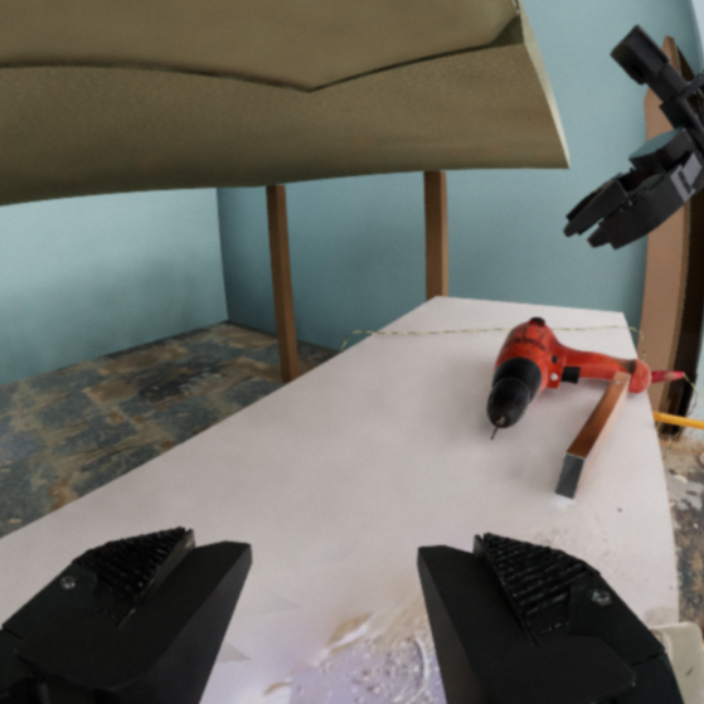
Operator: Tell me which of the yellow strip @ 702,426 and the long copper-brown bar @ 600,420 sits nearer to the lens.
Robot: long copper-brown bar
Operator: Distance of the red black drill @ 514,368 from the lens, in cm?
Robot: 41.4
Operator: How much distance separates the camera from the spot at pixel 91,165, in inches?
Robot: 20.2
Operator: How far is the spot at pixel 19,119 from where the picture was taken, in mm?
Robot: 221
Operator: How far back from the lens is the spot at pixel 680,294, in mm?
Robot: 1015
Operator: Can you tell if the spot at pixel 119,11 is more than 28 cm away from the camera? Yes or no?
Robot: No.
